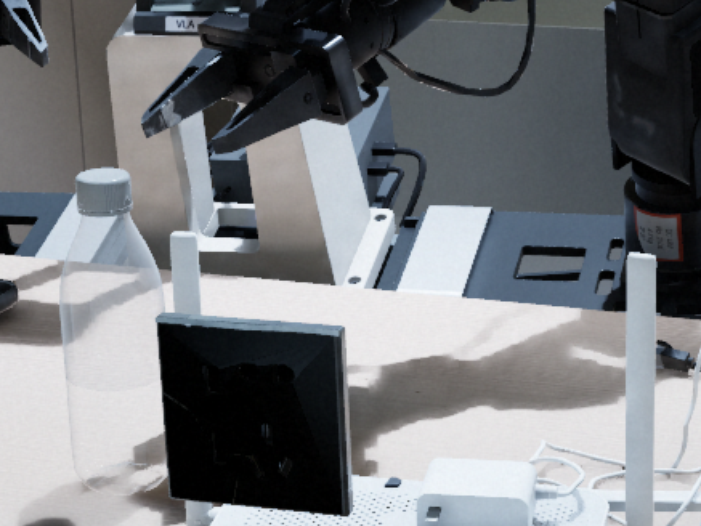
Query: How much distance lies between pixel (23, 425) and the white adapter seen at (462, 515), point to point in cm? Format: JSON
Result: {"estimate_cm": 37}
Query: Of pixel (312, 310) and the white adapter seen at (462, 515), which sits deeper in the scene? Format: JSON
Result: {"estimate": "pixel (312, 310)"}
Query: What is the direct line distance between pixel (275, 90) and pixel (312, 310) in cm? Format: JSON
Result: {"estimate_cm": 31}
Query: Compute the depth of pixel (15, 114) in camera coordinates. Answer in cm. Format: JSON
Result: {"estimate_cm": 263}
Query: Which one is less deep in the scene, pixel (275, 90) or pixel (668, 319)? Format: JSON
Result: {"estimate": "pixel (275, 90)"}
